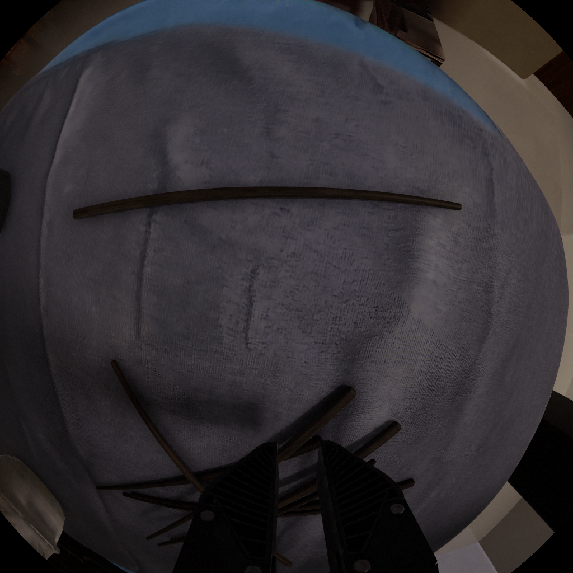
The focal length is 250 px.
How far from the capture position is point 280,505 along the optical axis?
0.414 ft

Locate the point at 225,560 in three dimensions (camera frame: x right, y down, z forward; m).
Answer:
(-0.016, 0.070, 0.034)

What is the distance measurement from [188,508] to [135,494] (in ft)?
0.182

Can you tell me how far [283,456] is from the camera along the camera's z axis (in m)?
0.126

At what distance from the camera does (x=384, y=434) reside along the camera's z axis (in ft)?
0.429

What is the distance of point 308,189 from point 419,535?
147 mm

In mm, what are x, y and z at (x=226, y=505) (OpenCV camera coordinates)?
(-20, 71, 58)

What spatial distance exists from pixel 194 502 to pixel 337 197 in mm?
251

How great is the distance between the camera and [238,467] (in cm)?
7.7

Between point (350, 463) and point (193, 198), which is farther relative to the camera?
point (193, 198)

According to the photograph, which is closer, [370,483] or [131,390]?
[370,483]

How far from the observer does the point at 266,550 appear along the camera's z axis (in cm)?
4.0

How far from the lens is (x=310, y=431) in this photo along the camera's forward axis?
5.00 inches

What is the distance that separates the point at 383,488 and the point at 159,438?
0.139 m

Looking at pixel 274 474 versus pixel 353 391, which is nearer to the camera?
pixel 274 474

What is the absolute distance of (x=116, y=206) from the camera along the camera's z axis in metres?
0.120

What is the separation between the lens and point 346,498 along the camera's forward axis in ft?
0.200

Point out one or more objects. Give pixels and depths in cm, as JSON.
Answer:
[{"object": "dark brown rod", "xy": [314, 426], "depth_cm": 12.7}]
